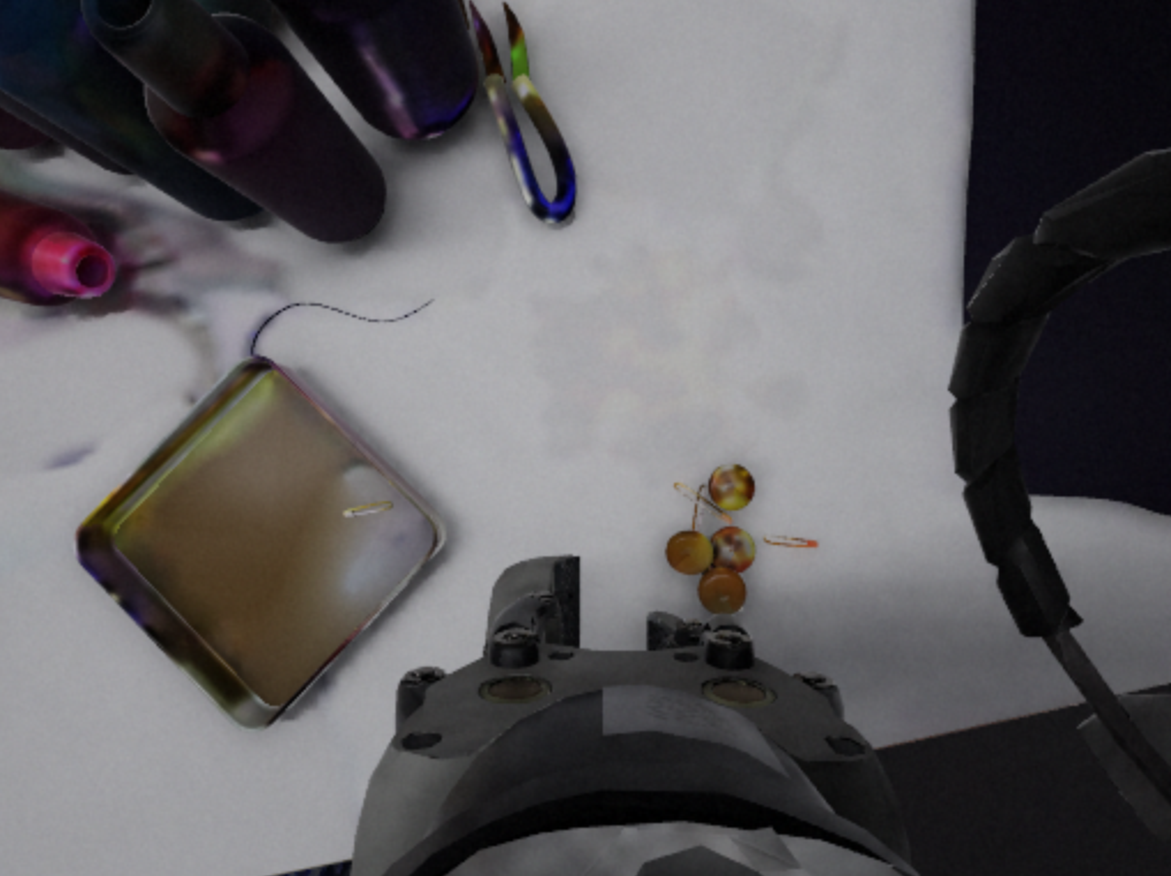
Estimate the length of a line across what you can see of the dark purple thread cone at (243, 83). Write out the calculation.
Actual size: about 4.6 cm
Edge pixels: (193, 160), (275, 36)
Size in the image = sqrt((275 - 193)^2 + (160 - 36)^2) = 149 px
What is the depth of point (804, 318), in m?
0.236
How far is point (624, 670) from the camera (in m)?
0.105
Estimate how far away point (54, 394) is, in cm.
24.6
